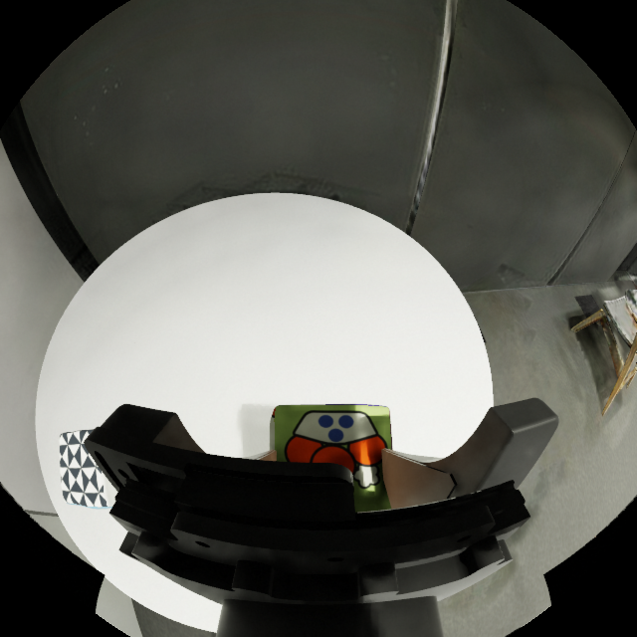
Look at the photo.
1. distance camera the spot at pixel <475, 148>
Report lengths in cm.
66.8 centimeters.
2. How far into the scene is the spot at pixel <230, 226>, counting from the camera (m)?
0.596 meters.
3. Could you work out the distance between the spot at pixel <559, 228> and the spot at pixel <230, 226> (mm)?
1775 millimeters.
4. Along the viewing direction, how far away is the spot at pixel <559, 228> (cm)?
98.9 centimeters.
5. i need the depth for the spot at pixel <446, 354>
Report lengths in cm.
39.0 centimeters.
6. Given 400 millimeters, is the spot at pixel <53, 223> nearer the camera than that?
No.
